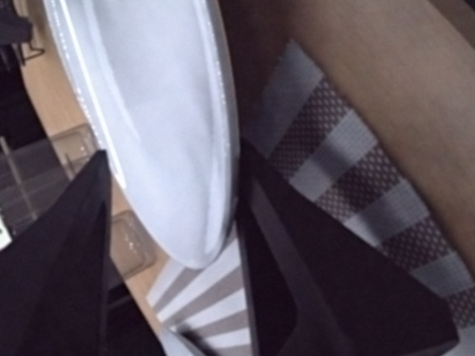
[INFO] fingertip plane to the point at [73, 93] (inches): 9
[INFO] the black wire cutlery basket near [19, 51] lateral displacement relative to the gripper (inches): 6 to the left
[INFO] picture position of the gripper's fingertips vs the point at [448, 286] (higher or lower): higher
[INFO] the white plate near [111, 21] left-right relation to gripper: left
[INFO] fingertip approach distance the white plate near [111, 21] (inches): 3
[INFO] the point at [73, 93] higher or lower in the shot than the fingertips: higher
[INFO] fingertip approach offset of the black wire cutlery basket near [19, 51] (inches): 11
